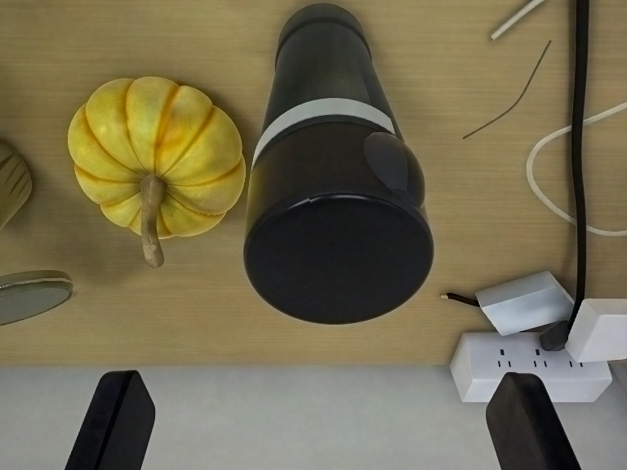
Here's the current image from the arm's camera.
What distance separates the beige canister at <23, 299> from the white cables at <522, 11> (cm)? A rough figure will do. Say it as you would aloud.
forty-three centimetres
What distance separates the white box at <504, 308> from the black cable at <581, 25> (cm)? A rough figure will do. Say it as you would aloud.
twenty-nine centimetres
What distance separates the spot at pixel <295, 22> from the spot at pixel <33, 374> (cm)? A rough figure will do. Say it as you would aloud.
sixty-two centimetres
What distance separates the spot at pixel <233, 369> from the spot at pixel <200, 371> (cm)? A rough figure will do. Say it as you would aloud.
five centimetres
